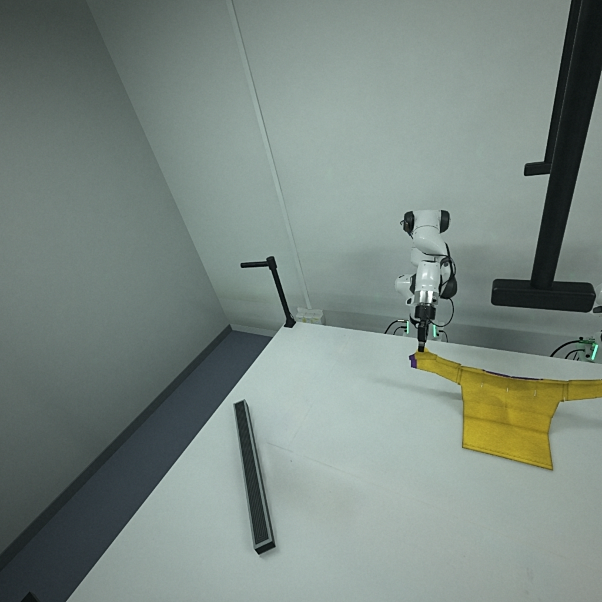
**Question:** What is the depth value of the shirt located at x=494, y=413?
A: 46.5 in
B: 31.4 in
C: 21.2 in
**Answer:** A: 46.5 in

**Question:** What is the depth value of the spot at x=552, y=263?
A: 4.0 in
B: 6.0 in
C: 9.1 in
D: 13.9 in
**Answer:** D: 13.9 in

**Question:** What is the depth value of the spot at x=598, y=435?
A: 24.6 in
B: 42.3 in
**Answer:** B: 42.3 in

